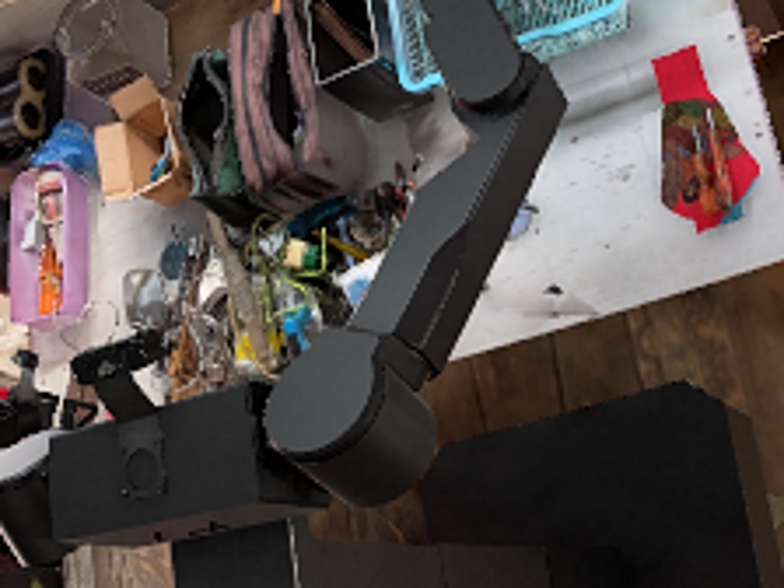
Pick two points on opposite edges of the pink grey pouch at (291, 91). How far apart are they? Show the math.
Actual size ≈ 29.6 cm
Opposite edges: (273, 0), (314, 206)
Size in the image = √((314 − 273)² + (206 − 0)²) = 210 px
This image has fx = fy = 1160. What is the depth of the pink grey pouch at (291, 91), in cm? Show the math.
Depth = focal length × actual size / size in the image = 1160 × 29.6 / 210 = 163.5 cm
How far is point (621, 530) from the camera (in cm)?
192.7
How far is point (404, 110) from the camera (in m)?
1.592
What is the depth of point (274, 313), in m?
1.584
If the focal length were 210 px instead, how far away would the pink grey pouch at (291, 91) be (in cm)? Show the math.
Depth = focal length × actual size / size in the image = 210 × 29.6 / 210 = 29.6 cm
